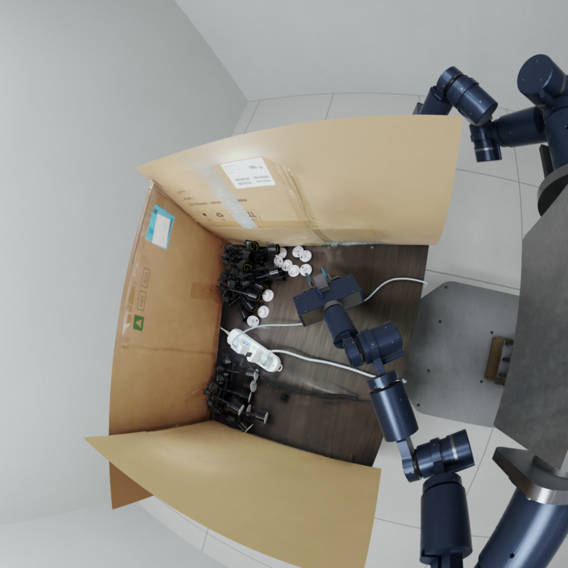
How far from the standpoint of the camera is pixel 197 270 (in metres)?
0.832

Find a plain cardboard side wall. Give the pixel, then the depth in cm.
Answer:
(317, 519), 37.0 cm

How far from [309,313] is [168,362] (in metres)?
0.400

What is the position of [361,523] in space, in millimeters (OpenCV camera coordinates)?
(136, 417, 363)

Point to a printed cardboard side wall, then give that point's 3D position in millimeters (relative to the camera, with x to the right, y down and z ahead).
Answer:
(402, 185), at (227, -190, 496)

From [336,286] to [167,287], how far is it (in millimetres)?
438

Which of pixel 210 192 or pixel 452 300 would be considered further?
pixel 452 300

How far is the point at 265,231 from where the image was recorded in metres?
0.791

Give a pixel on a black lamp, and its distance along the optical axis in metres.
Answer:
(233,406), 0.776 metres

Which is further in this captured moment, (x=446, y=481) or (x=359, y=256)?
(x=359, y=256)

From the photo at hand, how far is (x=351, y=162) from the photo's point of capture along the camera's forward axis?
487 mm

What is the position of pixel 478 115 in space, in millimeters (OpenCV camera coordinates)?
(337, -293, 356)

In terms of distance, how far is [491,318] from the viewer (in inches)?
36.04

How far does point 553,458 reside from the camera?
135 mm

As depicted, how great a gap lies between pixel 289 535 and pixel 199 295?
0.682 m

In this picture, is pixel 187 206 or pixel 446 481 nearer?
pixel 446 481

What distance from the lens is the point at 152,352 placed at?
2.166 feet

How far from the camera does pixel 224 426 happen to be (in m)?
0.839

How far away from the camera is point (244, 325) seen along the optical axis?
36.22 inches

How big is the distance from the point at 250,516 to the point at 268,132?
2.159 ft
